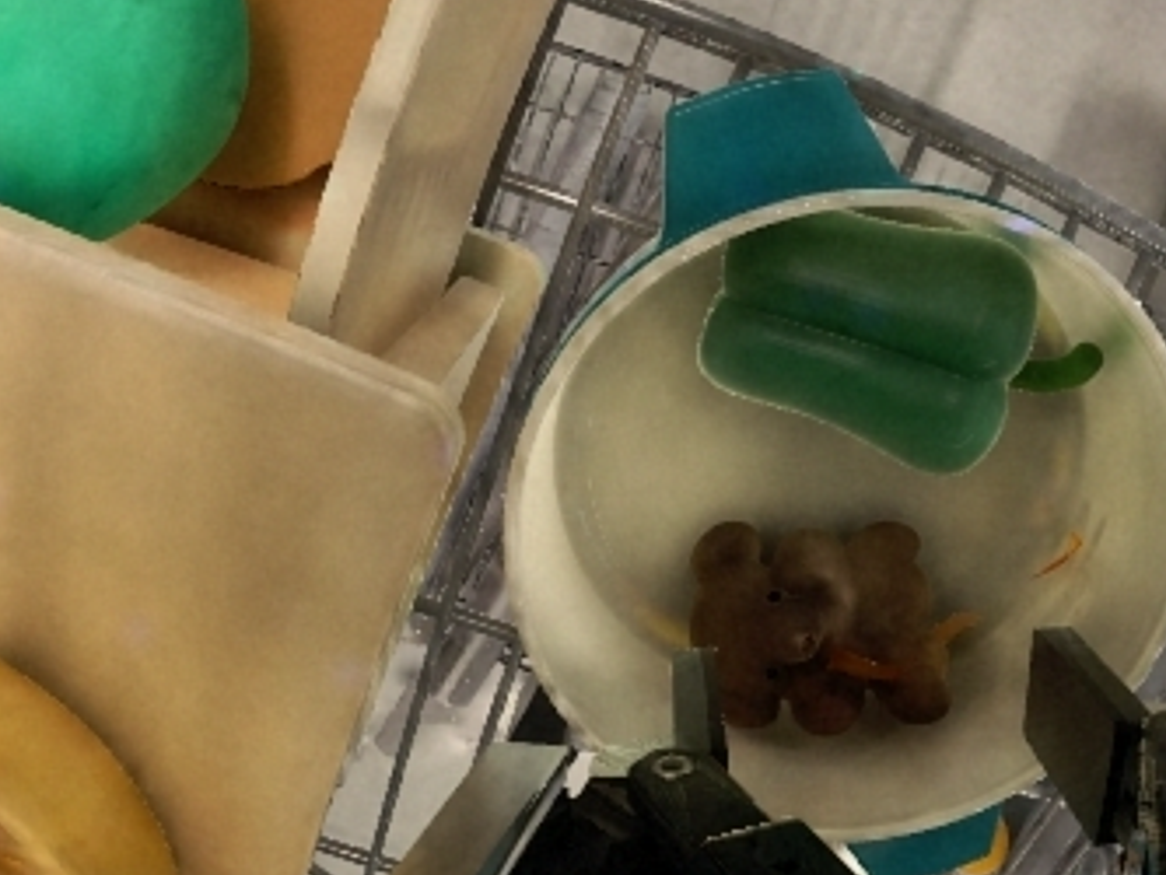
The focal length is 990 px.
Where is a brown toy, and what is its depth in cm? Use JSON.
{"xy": [782, 638], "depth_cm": 20.1}
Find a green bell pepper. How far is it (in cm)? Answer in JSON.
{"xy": [849, 306], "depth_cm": 16.3}
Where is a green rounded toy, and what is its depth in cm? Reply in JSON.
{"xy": [36, 68], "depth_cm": 9.9}
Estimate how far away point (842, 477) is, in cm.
21.9
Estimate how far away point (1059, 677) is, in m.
0.152
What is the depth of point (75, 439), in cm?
9.9
